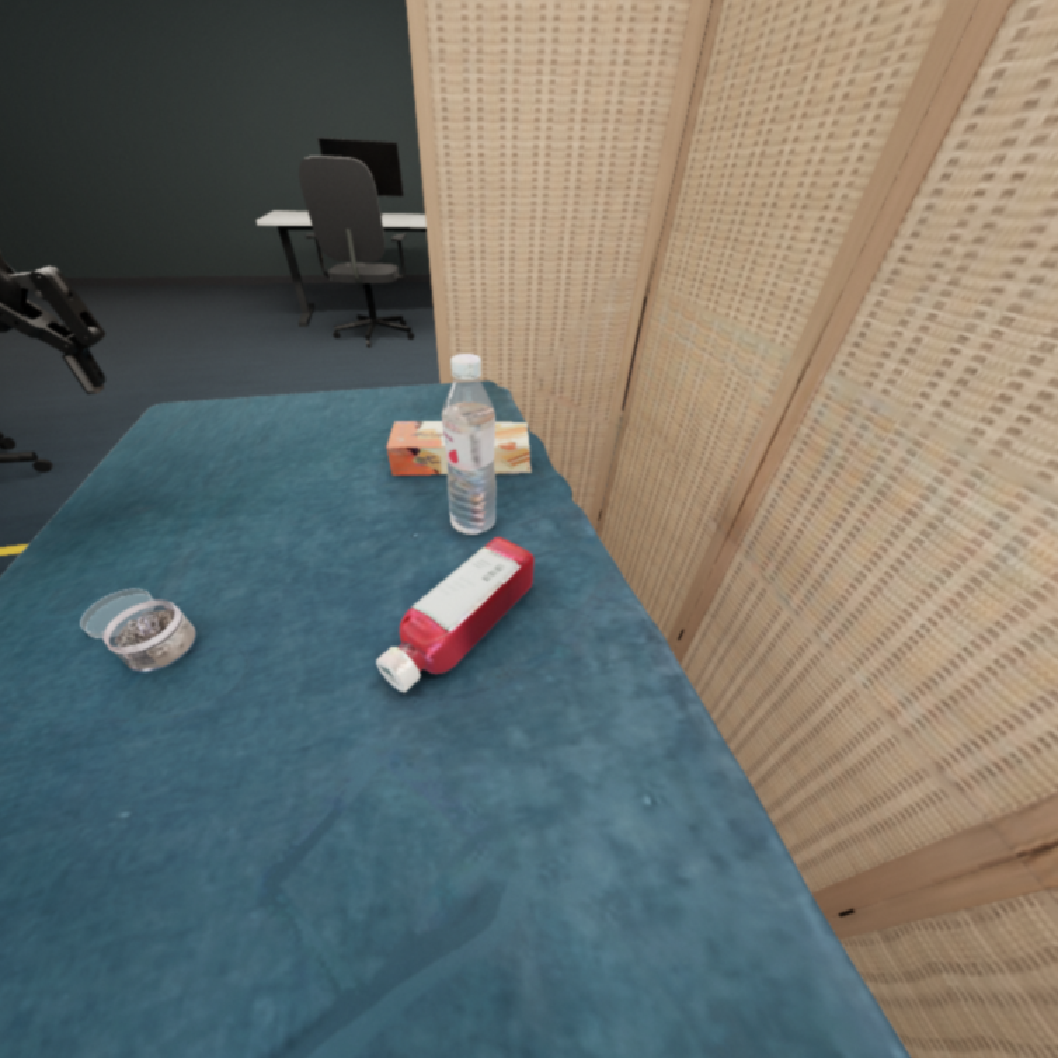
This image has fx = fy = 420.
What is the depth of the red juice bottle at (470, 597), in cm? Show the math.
Physical span ≈ 16.7 cm
Edge pixels: (411, 657), (521, 547)
Span in the image = √((521 - 411)² + (657 - 547)²) = 156 px
Distance = focal length · physical span / span in the image = 420 · 16.7 / 156 = 45.0 cm
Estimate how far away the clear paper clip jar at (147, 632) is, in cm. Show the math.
Physical span ≈ 7.1 cm
Edge pixels: (125, 610), (175, 660)
Span in the image = √((175 - 125)² + (660 - 610)²) = 71 px
Distance = focal length · physical span / span in the image = 420 · 7.1 / 71 = 42.0 cm
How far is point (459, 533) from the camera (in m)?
0.58
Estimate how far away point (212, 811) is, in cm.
32.8
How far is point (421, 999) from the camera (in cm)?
25.9
